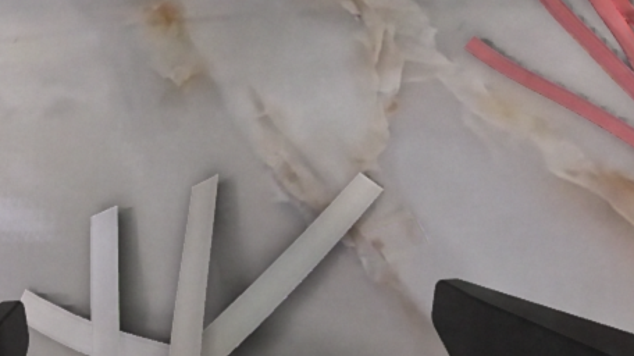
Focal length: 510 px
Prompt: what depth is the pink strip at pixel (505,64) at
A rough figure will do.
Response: The depth is 0.38 meters.

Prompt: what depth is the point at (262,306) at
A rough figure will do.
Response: The depth is 0.30 meters.

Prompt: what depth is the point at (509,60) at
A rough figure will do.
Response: The depth is 0.38 meters.

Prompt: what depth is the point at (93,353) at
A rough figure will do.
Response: The depth is 0.28 meters.

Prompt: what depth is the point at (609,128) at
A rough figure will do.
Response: The depth is 0.37 meters.

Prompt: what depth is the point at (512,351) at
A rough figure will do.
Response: The depth is 0.10 meters.

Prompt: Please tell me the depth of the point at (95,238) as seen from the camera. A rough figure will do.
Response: Depth: 0.30 meters.

